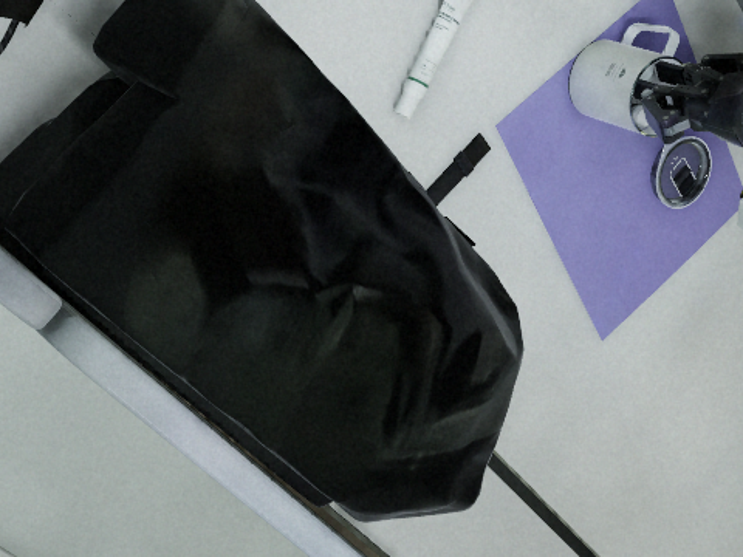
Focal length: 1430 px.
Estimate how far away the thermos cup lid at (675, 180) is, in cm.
160.2
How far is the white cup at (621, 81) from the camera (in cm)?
158.3
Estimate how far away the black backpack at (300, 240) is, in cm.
109.2
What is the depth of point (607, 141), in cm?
157.6
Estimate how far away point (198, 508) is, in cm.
142.5
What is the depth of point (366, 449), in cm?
102.6
